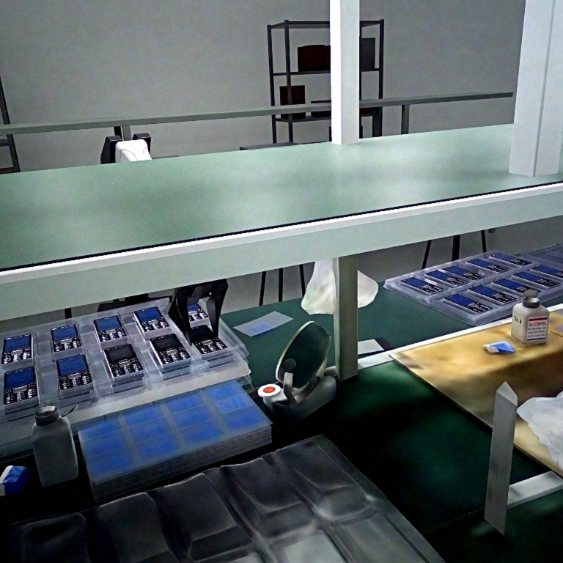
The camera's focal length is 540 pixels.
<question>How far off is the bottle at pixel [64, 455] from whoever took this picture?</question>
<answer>about 79.6 centimeters</answer>
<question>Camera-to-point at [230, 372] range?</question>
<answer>about 98.6 centimeters</answer>
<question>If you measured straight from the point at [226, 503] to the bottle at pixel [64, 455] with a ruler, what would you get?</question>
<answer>about 27.8 centimeters</answer>
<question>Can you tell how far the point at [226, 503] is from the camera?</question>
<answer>about 68.0 centimeters</answer>
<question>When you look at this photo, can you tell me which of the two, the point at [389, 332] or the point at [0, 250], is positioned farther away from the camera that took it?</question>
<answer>the point at [389, 332]</answer>
